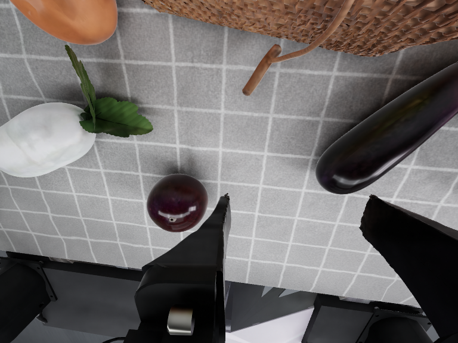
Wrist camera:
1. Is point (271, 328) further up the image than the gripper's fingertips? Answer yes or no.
no
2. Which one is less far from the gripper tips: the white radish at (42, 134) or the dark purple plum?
the dark purple plum
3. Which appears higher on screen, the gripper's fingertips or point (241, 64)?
point (241, 64)
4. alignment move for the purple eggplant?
right 8 cm, up 4 cm
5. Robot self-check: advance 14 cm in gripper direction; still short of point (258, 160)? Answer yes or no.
no
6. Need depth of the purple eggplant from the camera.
14 cm
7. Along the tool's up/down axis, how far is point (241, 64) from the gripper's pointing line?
up 9 cm
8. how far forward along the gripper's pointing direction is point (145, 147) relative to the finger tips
10 cm
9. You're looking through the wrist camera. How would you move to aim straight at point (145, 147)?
left 14 cm, up 1 cm
